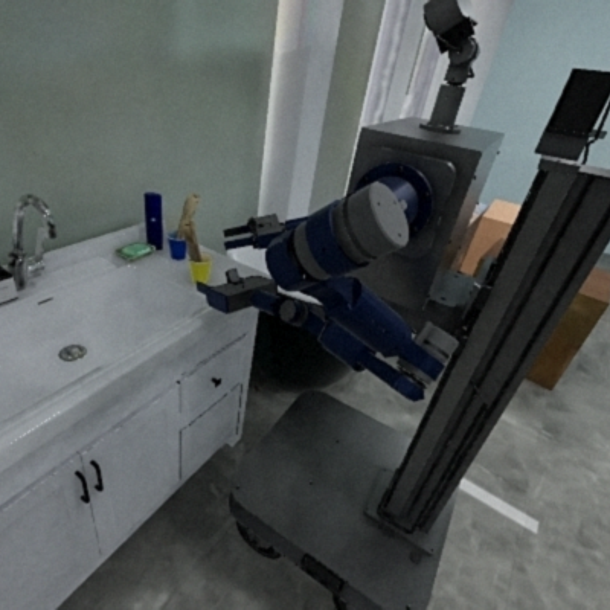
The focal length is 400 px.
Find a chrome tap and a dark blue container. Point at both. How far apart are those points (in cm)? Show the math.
Chrome tap: at (16, 260), depth ≈ 96.4 cm
Dark blue container: at (153, 226), depth ≈ 127.1 cm
Difference in the image plane ≈ 28.5 cm
Depth difference = 127.1 - 96.4 = 30.7 cm
Distance = √(difference in the image plane² + depth difference²) = √(28.5² + 30.7²) = 41.9 cm
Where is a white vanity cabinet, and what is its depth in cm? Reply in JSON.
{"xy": [195, 401], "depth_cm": 116.8}
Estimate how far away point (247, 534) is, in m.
1.297
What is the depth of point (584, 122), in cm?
55.4
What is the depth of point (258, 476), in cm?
112.6
